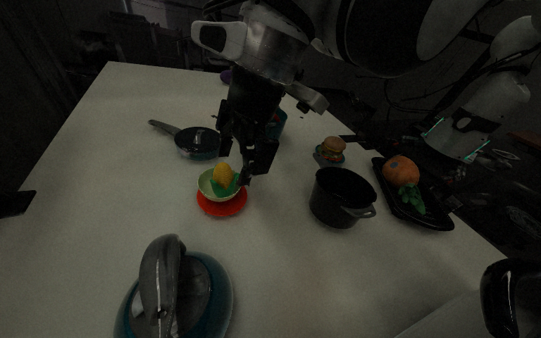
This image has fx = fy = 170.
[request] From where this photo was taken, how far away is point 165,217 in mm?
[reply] 300 millimetres
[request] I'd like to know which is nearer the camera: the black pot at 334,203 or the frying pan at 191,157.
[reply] The black pot
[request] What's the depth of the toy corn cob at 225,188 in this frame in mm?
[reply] 318 millimetres
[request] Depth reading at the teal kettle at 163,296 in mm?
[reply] 130 millimetres
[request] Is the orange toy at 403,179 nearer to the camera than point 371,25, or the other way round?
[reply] Point 371,25
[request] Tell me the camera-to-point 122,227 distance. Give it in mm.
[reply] 274 millimetres
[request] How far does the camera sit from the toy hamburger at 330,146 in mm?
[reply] 497 millimetres
